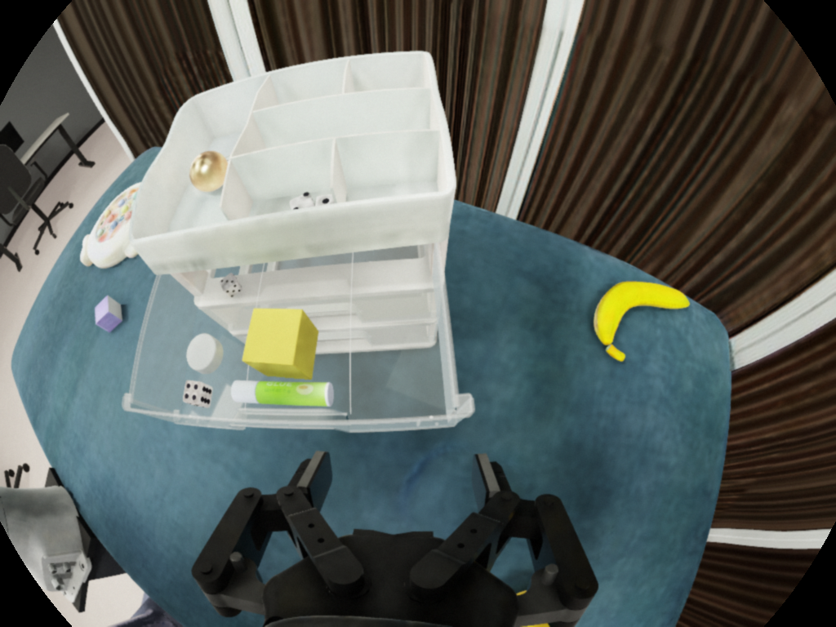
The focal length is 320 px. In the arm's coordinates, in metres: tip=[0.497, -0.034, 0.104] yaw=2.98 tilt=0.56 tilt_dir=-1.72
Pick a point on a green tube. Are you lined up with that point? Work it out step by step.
Green tube: pixel (291, 389)
Going straight down, the gripper lands at: (409, 460)
Gap right in the picture ≈ -0.066 m
Gap up in the picture ≈ 0.041 m
Picture right, in the arm's axes = (cos(yaw), sin(yaw)) = (cos(2.98), sin(2.98)) = (-0.987, 0.161)
Picture up, in the arm's axes = (-sin(yaw), cos(yaw)) = (-0.161, -0.987)
Move = gap right × picture right + gap up × picture up = -0.066 × (-0.987, 0.161) + 0.041 × (-0.161, -0.987) = (0.059, -0.051) m
New position = tip + move = (0.497, -0.034) + (0.059, -0.051) = (0.556, -0.085) m
Length of the move = √(0.059² + (-0.051)²) = 0.078 m
Lined up (within 0.02 m)? 0.078 ≥ 0.02, so no
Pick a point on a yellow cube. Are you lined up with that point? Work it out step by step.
Yellow cube: pixel (290, 349)
Going straight down, the gripper lands at: (409, 460)
Gap right in the picture ≈ -0.061 m
Gap up in the picture ≈ 0.060 m
Picture right, in the arm's axes = (cos(yaw), sin(yaw)) = (cos(2.98), sin(2.98)) = (-0.987, 0.161)
Picture up, in the arm's axes = (-sin(yaw), cos(yaw)) = (-0.161, -0.987)
Move = gap right × picture right + gap up × picture up = -0.061 × (-0.987, 0.161) + 0.060 × (-0.161, -0.987) = (0.051, -0.069) m
New position = tip + move = (0.497, -0.034) + (0.051, -0.069) = (0.548, -0.103) m
Length of the move = √(0.051² + (-0.069)²) = 0.086 m
Lined up (within 0.02 m)? 0.086 ≥ 0.02, so no
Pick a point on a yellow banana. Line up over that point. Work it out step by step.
Yellow banana: pixel (645, 292)
Going straight down, the gripper lands at: (409, 460)
Gap right in the picture ≈ 0.301 m
Gap up in the picture ≈ 0.174 m
Picture right, in the arm's axes = (cos(yaw), sin(yaw)) = (cos(2.98), sin(2.98)) = (-0.987, 0.161)
Picture up, in the arm's axes = (-sin(yaw), cos(yaw)) = (-0.161, -0.987)
Move = gap right × picture right + gap up × picture up = 0.301 × (-0.987, 0.161) + 0.174 × (-0.161, -0.987) = (-0.325, -0.123) m
New position = tip + move = (0.497, -0.034) + (-0.325, -0.123) = (0.172, -0.157) m
Length of the move = √((-0.325)² + (-0.123)²) = 0.347 m
Lined up to begin with (within 0.02 m)? 0.347 ≥ 0.02, so no
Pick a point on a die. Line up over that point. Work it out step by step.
Die: pixel (197, 397)
Going straight down, the gripper lands at: (409, 460)
Gap right in the picture ≈ -0.137 m
Gap up in the picture ≈ 0.029 m
Picture right, in the arm's axes = (cos(yaw), sin(yaw)) = (cos(2.98), sin(2.98)) = (-0.987, 0.161)
Picture up, in the arm's axes = (-sin(yaw), cos(yaw)) = (-0.161, -0.987)
Move = gap right × picture right + gap up × picture up = -0.137 × (-0.987, 0.161) + 0.029 × (-0.161, -0.987) = (0.131, -0.051) m
New position = tip + move = (0.497, -0.034) + (0.131, -0.051) = (0.628, -0.085) m
Length of the move = √(0.131² + (-0.051)²) = 0.141 m
Lined up to begin with (within 0.02 m)? 0.141 ≥ 0.02, so no
